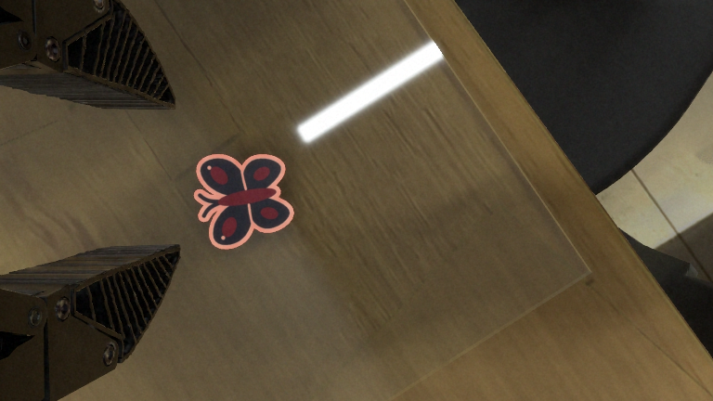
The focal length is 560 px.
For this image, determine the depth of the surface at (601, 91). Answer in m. Roughly 0.691 m.
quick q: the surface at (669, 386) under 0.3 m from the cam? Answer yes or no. yes
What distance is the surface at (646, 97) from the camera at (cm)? Depth: 68.6 cm.
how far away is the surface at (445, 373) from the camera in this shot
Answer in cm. I'd say 21.2 cm.
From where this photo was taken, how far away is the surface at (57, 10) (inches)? Looks like 4.9 in.
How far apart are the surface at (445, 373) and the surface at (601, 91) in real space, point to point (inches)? I get 23.0 in.
